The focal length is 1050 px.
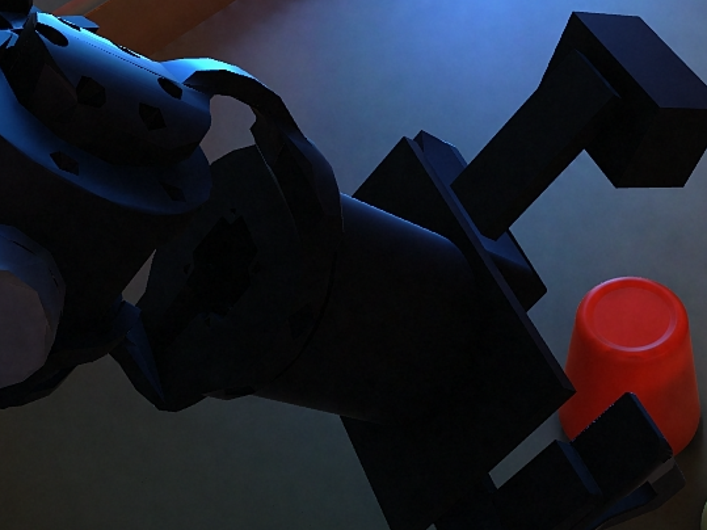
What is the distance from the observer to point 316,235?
0.777ft

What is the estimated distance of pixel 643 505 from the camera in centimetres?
32.6

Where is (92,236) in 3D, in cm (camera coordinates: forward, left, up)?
(19.6, 4.8, 0.5)

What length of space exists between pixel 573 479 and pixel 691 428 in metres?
0.318

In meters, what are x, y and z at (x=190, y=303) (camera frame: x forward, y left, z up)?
(0.269, 0.041, -0.010)

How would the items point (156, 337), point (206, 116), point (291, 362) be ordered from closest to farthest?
point (206, 116) < point (291, 362) < point (156, 337)

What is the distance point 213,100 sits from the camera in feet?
2.733

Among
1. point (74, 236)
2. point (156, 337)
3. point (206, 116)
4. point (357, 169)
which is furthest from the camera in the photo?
point (357, 169)

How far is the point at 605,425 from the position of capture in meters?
0.278

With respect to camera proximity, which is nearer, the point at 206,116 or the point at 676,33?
the point at 206,116

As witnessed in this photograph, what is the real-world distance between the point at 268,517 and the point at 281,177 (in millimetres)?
383

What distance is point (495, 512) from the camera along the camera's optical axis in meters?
0.287

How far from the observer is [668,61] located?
0.263 meters

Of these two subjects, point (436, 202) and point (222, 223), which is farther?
point (436, 202)

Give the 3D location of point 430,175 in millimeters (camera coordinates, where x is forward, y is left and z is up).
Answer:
(311, -23, 27)

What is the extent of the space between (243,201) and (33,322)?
0.084 meters

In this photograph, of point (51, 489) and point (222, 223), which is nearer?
point (222, 223)

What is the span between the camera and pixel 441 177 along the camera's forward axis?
330mm

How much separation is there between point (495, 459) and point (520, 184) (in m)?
0.071

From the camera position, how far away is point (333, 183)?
24.1cm

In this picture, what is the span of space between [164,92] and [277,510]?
0.413m

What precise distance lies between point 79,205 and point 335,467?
430 millimetres

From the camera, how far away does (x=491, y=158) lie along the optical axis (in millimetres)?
274
